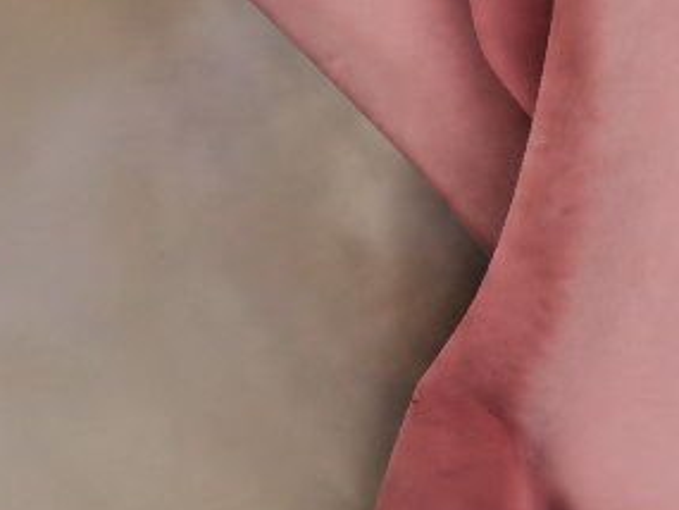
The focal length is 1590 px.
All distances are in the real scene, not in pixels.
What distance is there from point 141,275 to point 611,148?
0.130ft

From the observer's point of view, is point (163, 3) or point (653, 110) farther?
point (163, 3)

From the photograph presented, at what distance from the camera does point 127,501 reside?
4.61 inches

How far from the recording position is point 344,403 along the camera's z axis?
0.379 ft

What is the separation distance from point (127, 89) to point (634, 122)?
40mm

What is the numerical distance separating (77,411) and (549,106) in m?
0.044

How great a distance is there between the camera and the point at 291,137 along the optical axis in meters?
0.113

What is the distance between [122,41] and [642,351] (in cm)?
4.4

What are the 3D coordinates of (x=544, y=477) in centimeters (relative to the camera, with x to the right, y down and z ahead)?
(1.2, 1.3, 9.4)

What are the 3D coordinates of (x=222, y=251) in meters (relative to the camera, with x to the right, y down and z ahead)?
(-0.008, 0.000, 0.114)

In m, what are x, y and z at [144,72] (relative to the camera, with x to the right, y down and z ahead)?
(-0.014, -0.013, 0.112)

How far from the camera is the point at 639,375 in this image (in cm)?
9.2

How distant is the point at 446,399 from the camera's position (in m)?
0.097

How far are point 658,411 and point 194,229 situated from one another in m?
0.037

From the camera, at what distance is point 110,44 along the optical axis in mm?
112

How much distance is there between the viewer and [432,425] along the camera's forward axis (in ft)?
0.312

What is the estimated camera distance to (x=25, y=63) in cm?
11.2

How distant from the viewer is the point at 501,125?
4.27 inches
